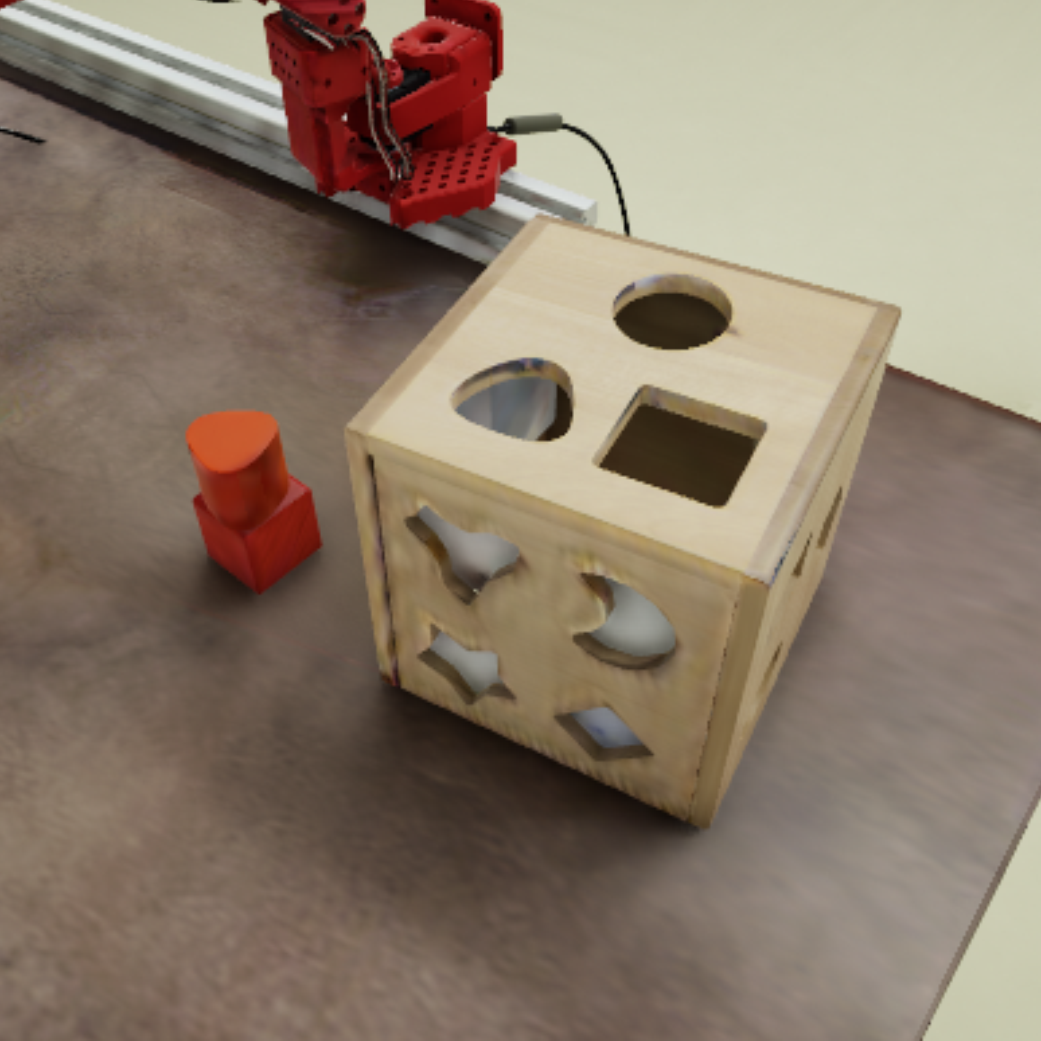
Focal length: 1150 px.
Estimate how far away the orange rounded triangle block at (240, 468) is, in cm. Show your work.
Actual span ~ 4.9 cm
Edges: (226, 411), (255, 527)
Span in the image = sqrt((255 - 226)**2 + (527 - 411)**2) = 120 px
Distance from the camera = focal length * actual span / span in the image = 1150 * 4.9 / 120 = 47.0 cm
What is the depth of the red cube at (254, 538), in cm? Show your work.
Actual span ~ 5.0 cm
Edges: (207, 548), (317, 525)
Span in the image = sqrt((317 - 207)**2 + (548 - 525)**2) = 112 px
Distance from the camera = focal length * actual span / span in the image = 1150 * 5.0 / 112 = 51.3 cm
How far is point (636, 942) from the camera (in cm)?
38.6
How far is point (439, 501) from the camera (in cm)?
36.4
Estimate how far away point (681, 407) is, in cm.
36.7
